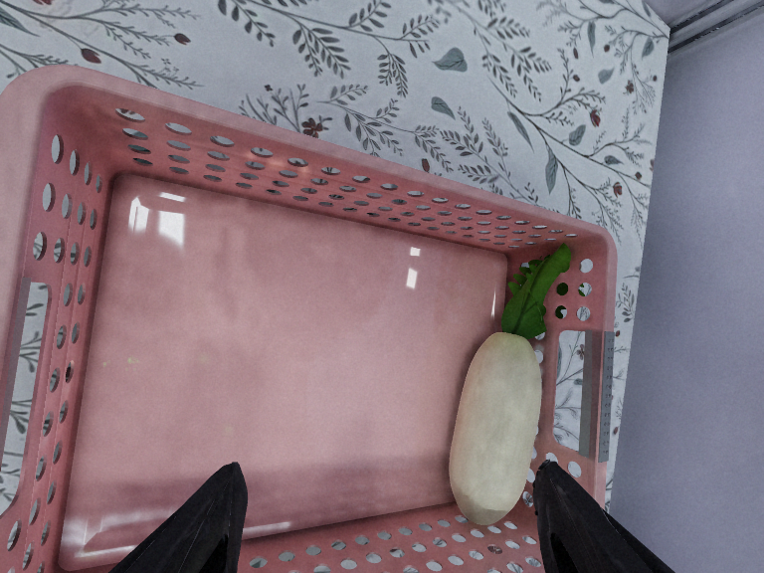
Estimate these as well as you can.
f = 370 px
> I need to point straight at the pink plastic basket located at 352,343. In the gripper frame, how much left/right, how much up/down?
In gripper coordinates, pointing the fingers straight at the pink plastic basket located at 352,343 calls for a shift of 0.9 inches to the left and 2.3 inches down.
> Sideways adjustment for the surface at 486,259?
The left-right offset of the surface at 486,259 with respect to the end effector is 3.1 inches to the right.
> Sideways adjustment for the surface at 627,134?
The left-right offset of the surface at 627,134 with respect to the end effector is 9.9 inches to the right.
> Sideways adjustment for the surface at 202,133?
The left-right offset of the surface at 202,133 with respect to the end effector is 2.7 inches to the left.
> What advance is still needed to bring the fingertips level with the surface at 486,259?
Depth-wise, along the approach, the surface at 486,259 lies in front of the fingers by 8.1 inches.
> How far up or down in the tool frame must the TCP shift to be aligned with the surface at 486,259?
The TCP, moving up or down in the tool frame to center on the surface at 486,259, needs to go 1.3 inches down.
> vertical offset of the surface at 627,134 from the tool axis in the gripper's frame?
The gripper's vertical error to the surface at 627,134, expressed in its own frame, is 1.6 inches up.
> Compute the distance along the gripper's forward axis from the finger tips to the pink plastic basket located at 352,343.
The along-axis distance from the fingertips to the pink plastic basket located at 352,343 works out to 5.1 inches.
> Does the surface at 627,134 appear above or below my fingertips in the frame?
The surface at 627,134 appears above the fingertips in the frame.
